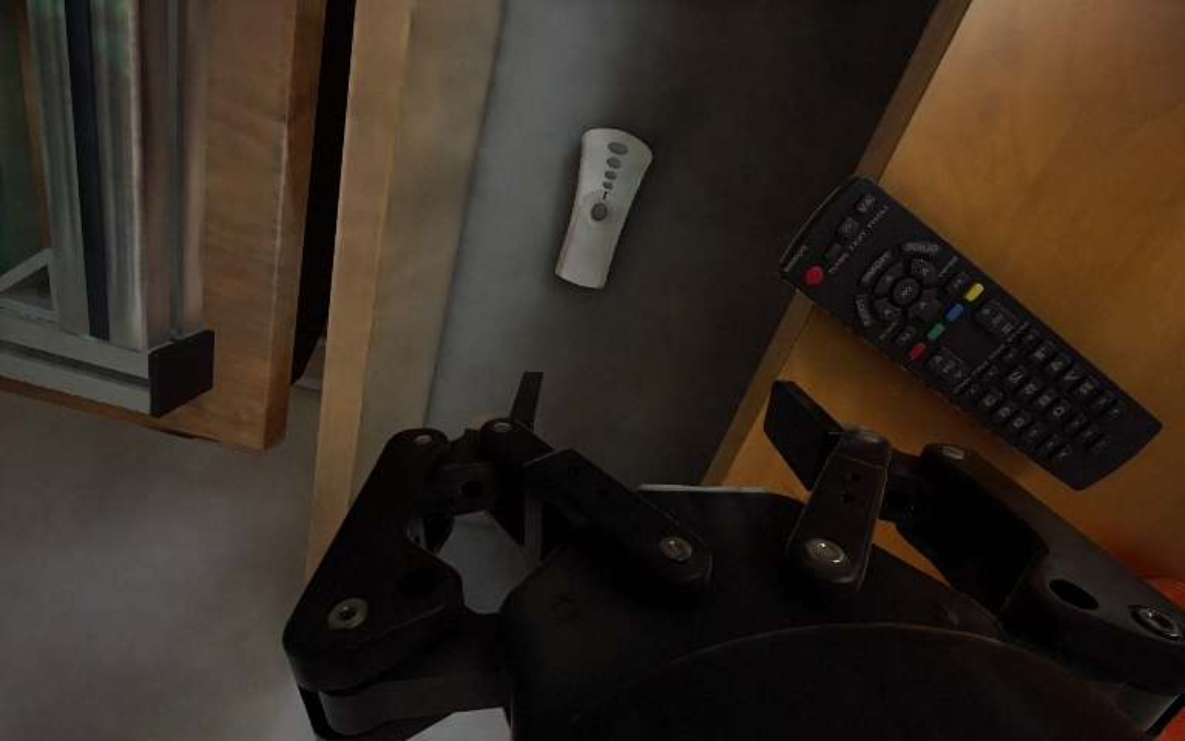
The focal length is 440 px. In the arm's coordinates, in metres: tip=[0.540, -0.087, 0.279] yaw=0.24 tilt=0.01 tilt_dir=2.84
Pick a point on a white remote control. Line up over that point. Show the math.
White remote control: at (594, 215)
Going straight down, the gripper lands at: (611, 263)
Offset right in the image ~ -0.020 m
Offset up in the image ~ 0.046 m
Image right, in the arm's axes = (cos(yaw), sin(yaw)) = (cos(0.24), sin(0.24)) = (0.971, 0.238)
Image up, in the arm's axes = (-sin(yaw), cos(yaw)) = (-0.238, 0.971)
Move = offset right * image right + offset up * image up = -0.020 * (0.971, 0.238) + 0.046 * (-0.238, 0.971) = (-0.030, 0.040) m
New position = tip + move = (0.540, -0.087) + (-0.030, 0.040) = (0.510, -0.047) m
Length of the move = sqrt((-0.030)**2 + 0.040**2) = 0.050 m
Lined up already (within 0.02 m)? 0.050 >= 0.02, so no
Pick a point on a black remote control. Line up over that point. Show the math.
Black remote control: at (883, 250)
Going straight down, the gripper lands at: (611, 263)
Offset right in the image ~ 0.094 m
Offset up in the image ~ 0.052 m
Image right, in the arm's axes = (cos(yaw), sin(yaw)) = (cos(0.24), sin(0.24)) = (0.971, 0.238)
Image up, in the arm's axes = (-sin(yaw), cos(yaw)) = (-0.238, 0.971)
Move = offset right * image right + offset up * image up = 0.094 * (0.971, 0.238) + 0.052 * (-0.238, 0.971) = (0.079, 0.073) m
New position = tip + move = (0.540, -0.087) + (0.079, 0.073) = (0.619, -0.014) m
Length of the move = sqrt(0.079**2 + 0.073**2) = 0.108 m
Lined up already (within 0.02 m)? 0.108 >= 0.02, so no
